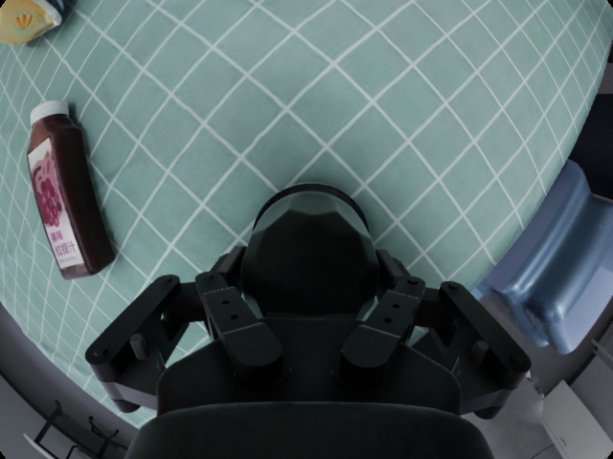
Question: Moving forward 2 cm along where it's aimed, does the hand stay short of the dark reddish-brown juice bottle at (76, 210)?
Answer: No

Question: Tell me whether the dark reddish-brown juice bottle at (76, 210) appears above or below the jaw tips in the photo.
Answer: Above

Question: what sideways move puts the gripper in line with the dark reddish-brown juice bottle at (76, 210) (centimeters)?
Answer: Left by 18.8 cm

